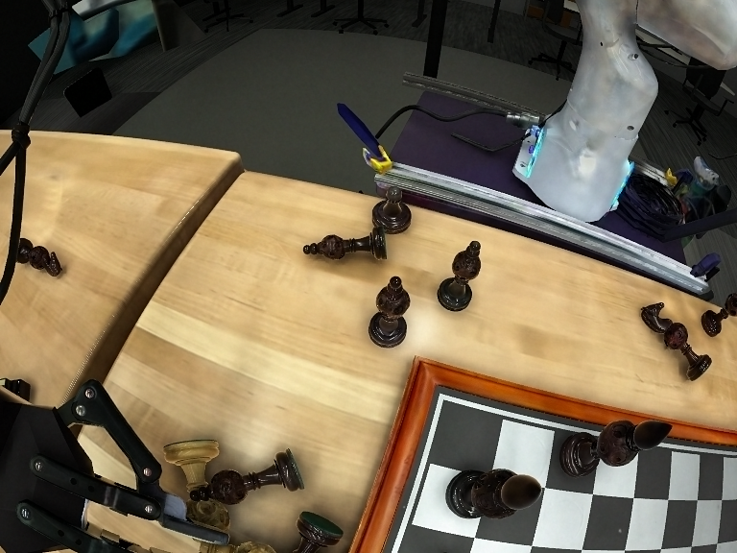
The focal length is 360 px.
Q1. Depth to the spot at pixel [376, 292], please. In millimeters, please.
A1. 283 millimetres

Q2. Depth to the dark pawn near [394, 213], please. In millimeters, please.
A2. 310 millimetres

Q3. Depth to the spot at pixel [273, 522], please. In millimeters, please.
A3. 182 millimetres

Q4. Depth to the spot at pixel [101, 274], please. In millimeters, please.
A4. 282 millimetres

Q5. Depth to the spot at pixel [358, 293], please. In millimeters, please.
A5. 282 millimetres

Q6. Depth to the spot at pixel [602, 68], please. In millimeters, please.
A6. 295 millimetres

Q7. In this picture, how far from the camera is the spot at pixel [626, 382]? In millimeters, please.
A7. 238 millimetres

